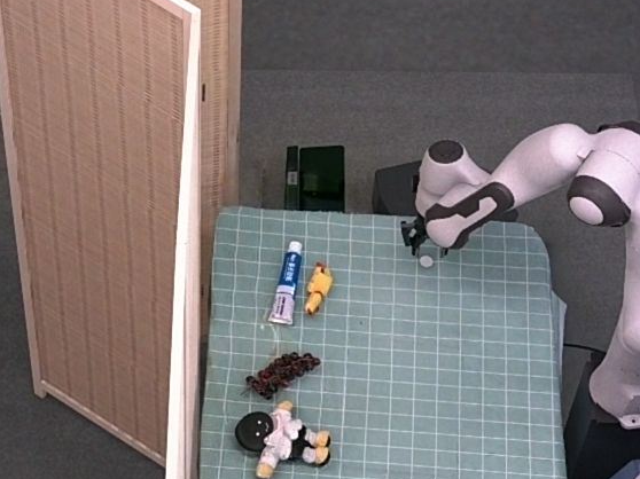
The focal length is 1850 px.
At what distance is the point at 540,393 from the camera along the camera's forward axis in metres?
3.804

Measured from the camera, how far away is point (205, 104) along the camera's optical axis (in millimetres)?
3918

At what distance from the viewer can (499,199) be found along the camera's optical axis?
3.460 metres

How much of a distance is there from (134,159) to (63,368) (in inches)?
39.82

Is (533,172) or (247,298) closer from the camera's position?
(533,172)

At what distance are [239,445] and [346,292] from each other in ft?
1.437

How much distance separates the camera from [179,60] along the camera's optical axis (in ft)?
10.560

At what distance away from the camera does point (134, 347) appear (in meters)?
4.118

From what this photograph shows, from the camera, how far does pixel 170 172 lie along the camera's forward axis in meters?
3.499

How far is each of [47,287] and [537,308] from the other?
110.2cm

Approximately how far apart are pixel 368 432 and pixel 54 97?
914mm

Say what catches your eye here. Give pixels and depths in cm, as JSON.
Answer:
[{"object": "yellow rubber chicken", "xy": [320, 290], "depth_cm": 389.5}]

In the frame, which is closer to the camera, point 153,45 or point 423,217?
point 153,45

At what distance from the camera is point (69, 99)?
3.557 m

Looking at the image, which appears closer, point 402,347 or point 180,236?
point 180,236

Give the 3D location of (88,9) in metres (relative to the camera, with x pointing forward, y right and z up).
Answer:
(3.296, -0.412, 0.410)

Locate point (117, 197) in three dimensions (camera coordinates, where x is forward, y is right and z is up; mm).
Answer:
(3700, -405, 84)

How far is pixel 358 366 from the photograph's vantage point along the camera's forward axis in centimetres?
381.7
